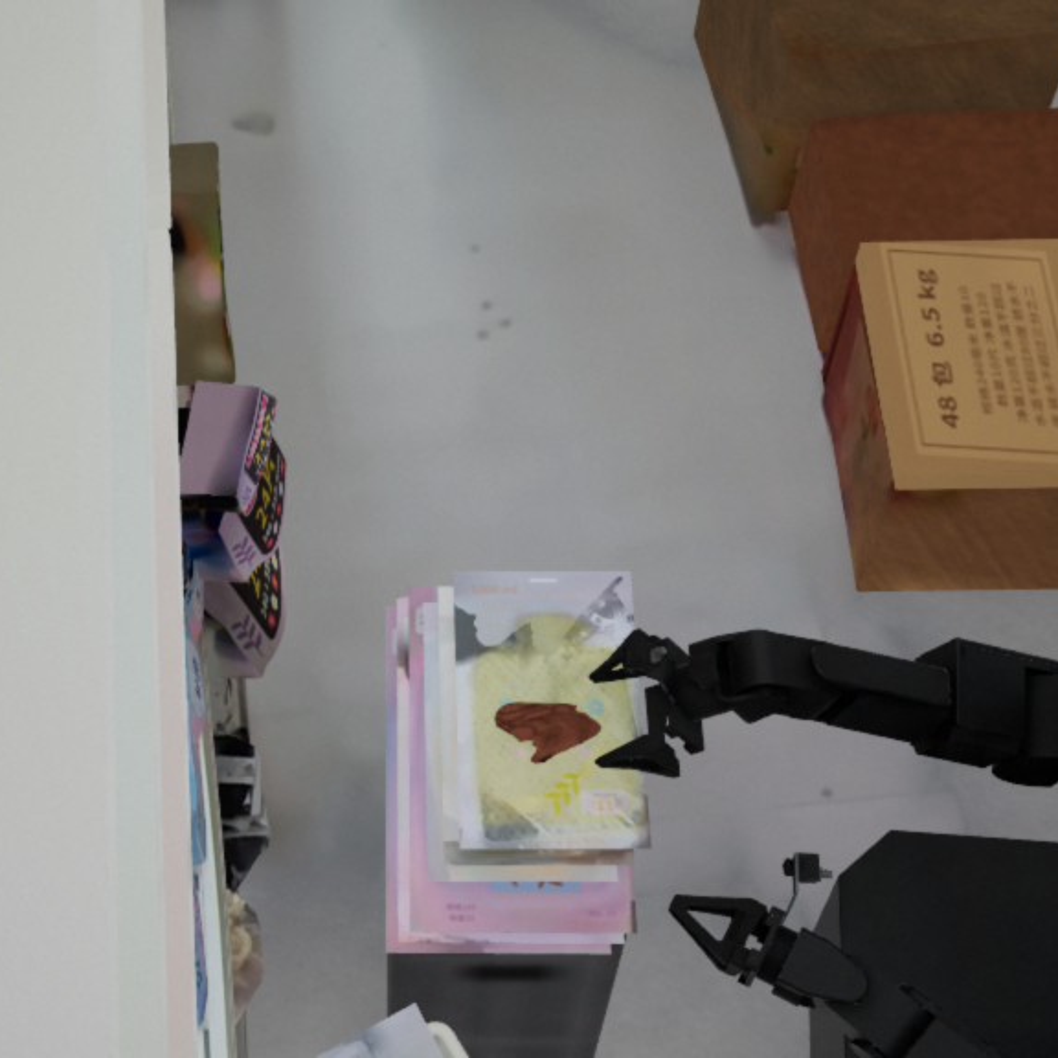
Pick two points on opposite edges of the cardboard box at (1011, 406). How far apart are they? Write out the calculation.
True size ≈ 46.6 cm
Opposite edges: (1008, 240), (1015, 589)
Apparent size = √((1015 − 1008)² + (589 − 240)²) = 349 px
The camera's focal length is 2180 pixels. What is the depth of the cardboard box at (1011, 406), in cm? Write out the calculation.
Distance = focal length × true size ÷ apparent size = 2180 × 46.6 ÷ 349 = 291.1 cm
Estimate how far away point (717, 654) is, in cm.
210.5
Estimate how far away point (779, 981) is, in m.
2.067
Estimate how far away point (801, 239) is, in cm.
323.4
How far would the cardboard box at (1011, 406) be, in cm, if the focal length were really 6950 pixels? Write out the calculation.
Distance = focal length × true size ÷ apparent size = 6950 × 46.6 ÷ 349 = 928.0 cm
